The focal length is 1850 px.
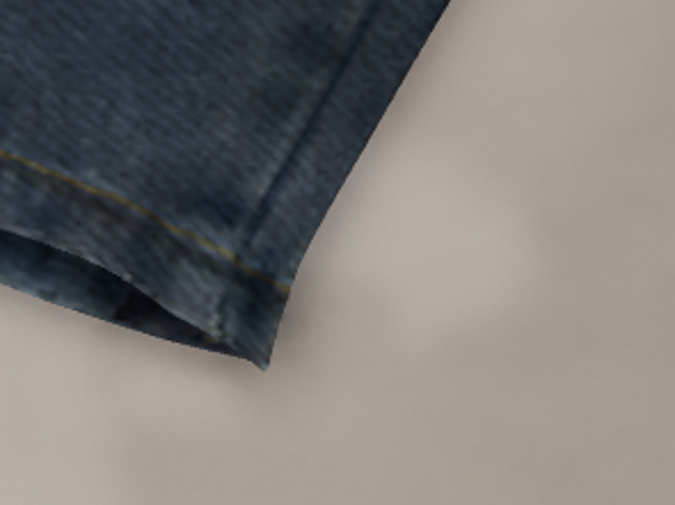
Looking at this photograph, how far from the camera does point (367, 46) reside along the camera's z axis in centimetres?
30.6

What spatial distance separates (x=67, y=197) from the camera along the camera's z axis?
1.017ft

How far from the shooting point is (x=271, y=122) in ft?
1.01

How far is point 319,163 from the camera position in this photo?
1.014 ft

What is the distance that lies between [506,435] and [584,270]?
31 millimetres

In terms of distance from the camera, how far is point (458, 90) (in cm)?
31.2

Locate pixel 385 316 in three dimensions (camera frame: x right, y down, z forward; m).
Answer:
(0.008, 0.011, 0.319)

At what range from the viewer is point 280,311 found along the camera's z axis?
1.024 ft

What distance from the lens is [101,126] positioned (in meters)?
0.31

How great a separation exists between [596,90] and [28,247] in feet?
0.33

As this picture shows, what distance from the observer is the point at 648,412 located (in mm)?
319

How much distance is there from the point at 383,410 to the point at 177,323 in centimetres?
3.8

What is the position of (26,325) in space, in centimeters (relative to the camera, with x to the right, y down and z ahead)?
(-5.4, 1.3, 32.2)

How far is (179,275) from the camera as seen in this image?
0.30m

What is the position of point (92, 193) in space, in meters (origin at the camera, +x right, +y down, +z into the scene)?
(-0.041, -0.010, 0.310)
